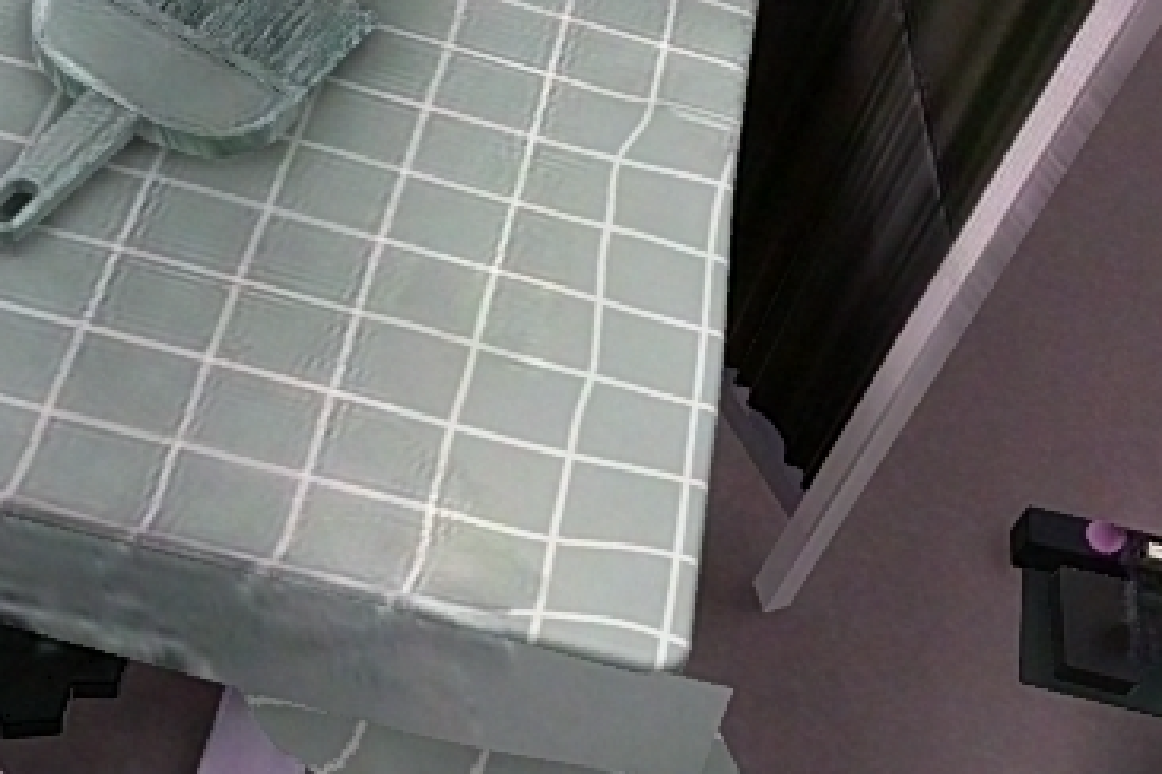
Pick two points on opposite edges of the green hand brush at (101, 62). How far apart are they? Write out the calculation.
Real size ≈ 10.2 cm
Edge pixels: (32, 6), (218, 158)
Size in the image = √((218 - 32)² + (158 - 6)²) = 240 px
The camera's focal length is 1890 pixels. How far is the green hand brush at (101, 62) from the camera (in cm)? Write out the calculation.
Depth = focal length × real size / size in the image = 1890 × 10.2 / 240 = 80.3 cm
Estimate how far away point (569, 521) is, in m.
0.732
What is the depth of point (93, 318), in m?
0.726
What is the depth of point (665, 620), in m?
0.718
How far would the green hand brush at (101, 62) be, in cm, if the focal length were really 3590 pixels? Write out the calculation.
Depth = focal length × real size / size in the image = 3590 × 10.2 / 240 = 152.6 cm
